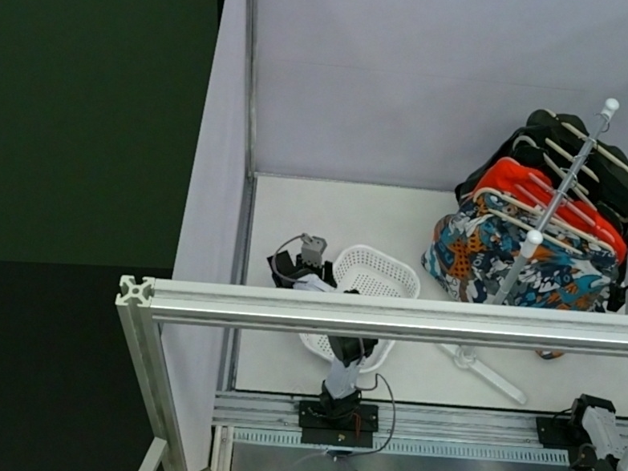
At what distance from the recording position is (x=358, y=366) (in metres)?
1.56

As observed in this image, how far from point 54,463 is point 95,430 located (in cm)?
16.5

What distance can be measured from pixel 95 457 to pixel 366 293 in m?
1.16

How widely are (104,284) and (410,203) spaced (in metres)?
1.31

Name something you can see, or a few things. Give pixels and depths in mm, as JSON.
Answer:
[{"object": "white plastic basket", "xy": [401, 288], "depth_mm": 2057}]

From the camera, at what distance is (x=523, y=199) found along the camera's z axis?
179.9 cm

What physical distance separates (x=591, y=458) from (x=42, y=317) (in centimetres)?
197.3

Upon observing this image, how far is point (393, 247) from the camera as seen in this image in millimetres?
2142

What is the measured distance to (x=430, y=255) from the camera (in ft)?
6.63

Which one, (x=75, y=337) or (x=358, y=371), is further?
(x=75, y=337)

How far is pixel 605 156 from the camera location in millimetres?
1815

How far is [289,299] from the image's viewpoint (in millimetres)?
868

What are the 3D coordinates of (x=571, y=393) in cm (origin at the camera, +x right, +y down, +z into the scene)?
(68.3, 42.0, 192.4)

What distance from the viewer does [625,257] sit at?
1.84m

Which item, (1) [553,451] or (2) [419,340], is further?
(1) [553,451]

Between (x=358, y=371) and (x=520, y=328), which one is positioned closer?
(x=520, y=328)

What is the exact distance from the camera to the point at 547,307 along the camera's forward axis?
181.4 cm

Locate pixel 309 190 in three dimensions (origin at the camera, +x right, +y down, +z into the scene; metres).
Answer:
(-0.012, -0.141, 2.238)
